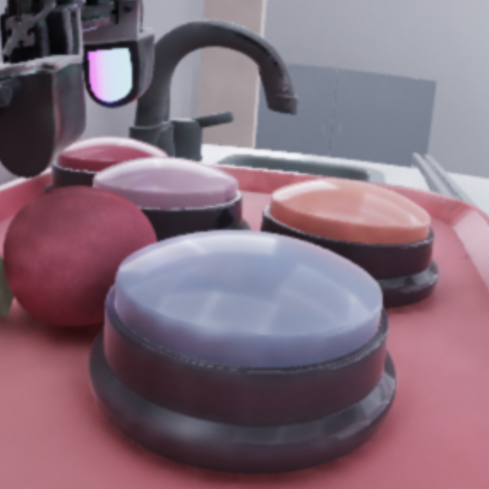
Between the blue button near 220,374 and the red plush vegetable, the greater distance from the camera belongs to the red plush vegetable.
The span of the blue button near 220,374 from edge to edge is 8.0 cm.
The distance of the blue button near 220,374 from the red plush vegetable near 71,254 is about 7.2 cm.
